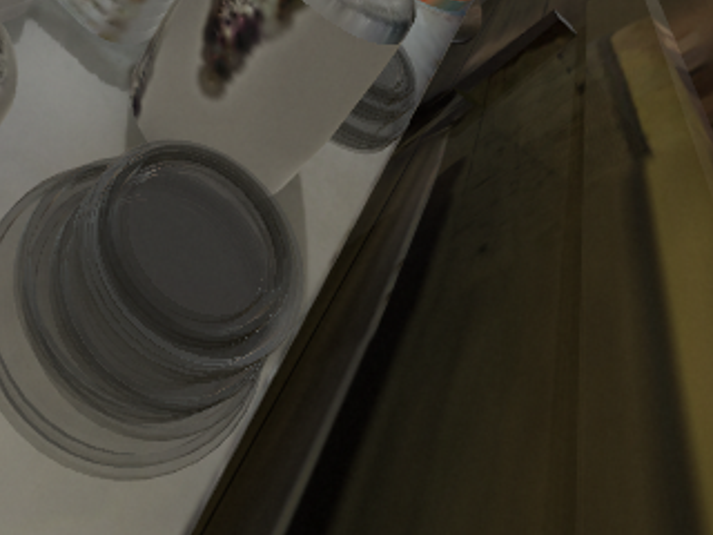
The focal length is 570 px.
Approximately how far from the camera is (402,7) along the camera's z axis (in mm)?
159

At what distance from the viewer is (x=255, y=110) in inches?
6.39

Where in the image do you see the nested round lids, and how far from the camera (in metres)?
(114, 373), 0.119 metres

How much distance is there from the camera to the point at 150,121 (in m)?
0.175

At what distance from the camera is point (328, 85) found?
16.1 cm

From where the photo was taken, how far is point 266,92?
158mm

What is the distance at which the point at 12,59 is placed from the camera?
0.111 metres

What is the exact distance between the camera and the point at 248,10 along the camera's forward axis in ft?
0.468

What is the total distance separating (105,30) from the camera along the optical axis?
181 millimetres
